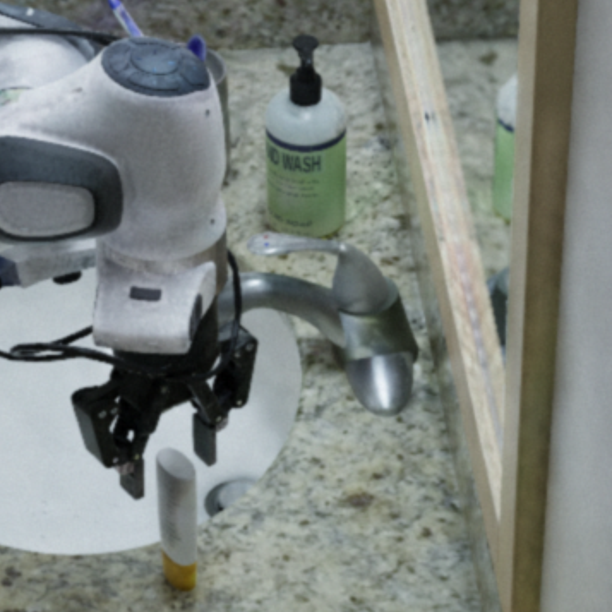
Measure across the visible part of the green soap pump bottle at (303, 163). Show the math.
Physical span ≈ 6.6 cm
Edges: (266, 163), (345, 163)
Span in pixels = 345 − 266 = 79 px
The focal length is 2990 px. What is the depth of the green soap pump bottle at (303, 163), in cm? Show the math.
Depth = focal length × physical span ÷ span in pixels = 2990 × 6.6 ÷ 79 = 249.8 cm
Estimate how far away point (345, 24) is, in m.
2.74
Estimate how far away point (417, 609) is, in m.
2.19
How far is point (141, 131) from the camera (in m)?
1.91
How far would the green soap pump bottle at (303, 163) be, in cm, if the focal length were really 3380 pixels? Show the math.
Depth = focal length × physical span ÷ span in pixels = 3380 × 6.6 ÷ 79 = 282.4 cm
